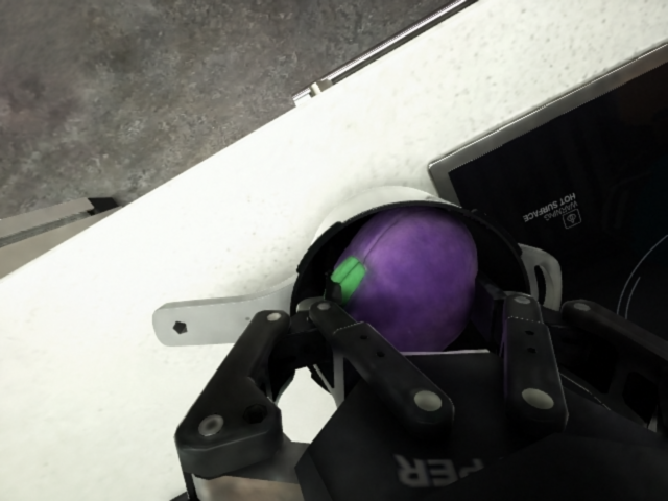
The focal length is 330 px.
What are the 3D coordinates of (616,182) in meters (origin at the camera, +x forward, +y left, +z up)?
(0.210, -0.181, 0.044)

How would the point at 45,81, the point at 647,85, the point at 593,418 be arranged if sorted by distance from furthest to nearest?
1. the point at 45,81
2. the point at 647,85
3. the point at 593,418

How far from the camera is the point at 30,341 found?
25.4 cm

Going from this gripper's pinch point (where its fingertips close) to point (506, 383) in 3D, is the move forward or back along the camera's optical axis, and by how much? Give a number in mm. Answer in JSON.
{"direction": "back", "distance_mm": 95}

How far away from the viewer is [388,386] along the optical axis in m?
0.079

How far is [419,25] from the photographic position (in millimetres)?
437

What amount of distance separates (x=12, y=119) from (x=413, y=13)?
125.9cm

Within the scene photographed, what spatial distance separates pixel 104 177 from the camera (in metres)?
1.078

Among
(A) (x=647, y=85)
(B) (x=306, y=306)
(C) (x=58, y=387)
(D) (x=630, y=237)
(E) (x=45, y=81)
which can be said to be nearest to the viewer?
(B) (x=306, y=306)

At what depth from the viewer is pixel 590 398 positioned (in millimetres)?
265

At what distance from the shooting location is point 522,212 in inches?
8.53

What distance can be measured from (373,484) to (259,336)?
5.7 centimetres

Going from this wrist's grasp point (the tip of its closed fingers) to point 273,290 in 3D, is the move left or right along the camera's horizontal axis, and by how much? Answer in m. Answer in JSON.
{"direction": "left", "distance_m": 0.064}

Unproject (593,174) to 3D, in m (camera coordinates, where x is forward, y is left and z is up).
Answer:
(0.209, -0.165, 0.048)

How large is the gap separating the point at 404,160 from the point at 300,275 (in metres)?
0.110

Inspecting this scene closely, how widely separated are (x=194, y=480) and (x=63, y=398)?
28.3 cm

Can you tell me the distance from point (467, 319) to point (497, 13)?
17.2 cm

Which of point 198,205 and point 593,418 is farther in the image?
point 198,205

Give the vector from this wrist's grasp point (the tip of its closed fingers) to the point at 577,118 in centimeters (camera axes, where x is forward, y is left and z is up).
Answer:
(2.3, -11.3, 9.5)

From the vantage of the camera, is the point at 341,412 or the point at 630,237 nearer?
the point at 341,412

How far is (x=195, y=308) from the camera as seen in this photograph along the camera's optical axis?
16.4cm

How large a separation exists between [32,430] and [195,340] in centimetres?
24.4

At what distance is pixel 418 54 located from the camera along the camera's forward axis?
0.192 metres

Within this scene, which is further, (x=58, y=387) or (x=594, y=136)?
(x=58, y=387)

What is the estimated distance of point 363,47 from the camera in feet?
3.142

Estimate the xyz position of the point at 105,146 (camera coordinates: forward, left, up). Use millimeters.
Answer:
(1047, 727, 331)

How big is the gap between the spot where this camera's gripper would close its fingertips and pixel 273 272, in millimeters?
98
